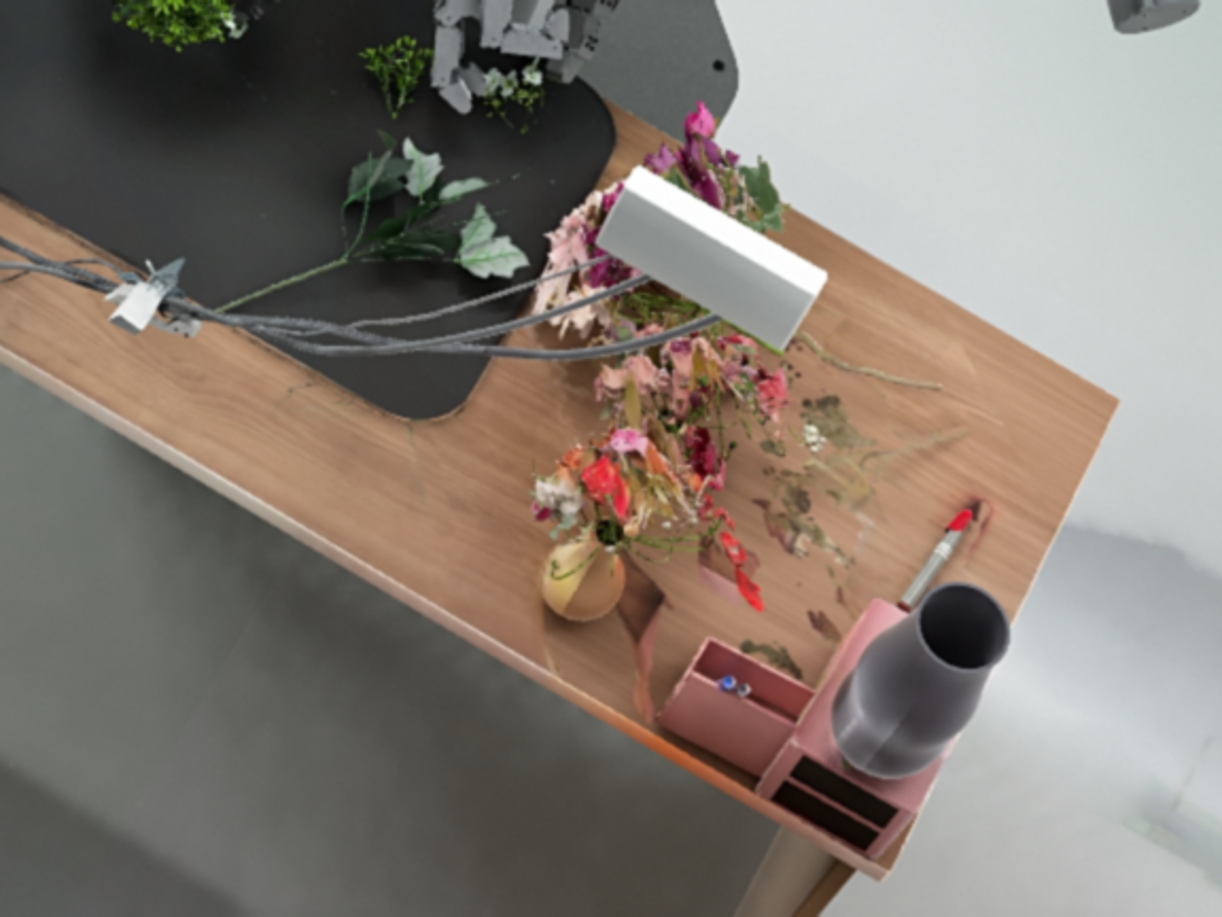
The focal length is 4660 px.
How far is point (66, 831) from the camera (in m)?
4.403
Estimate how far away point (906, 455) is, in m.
3.908
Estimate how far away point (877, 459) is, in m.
3.900
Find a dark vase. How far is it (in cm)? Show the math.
Location: (906, 716)
Edge pixels: (875, 636), (967, 721)
Apparent span = sqrt((967 - 875)**2 + (721 - 636)**2) = 125 px
Physical span ~ 9.5 cm
Distance from the camera = focal length * physical span / apparent span = 4660 * 9.5 / 125 = 354.2 cm
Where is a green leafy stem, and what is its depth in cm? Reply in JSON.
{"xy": [484, 260], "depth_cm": 384.7}
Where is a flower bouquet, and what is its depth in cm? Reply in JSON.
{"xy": [690, 361], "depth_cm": 368.5}
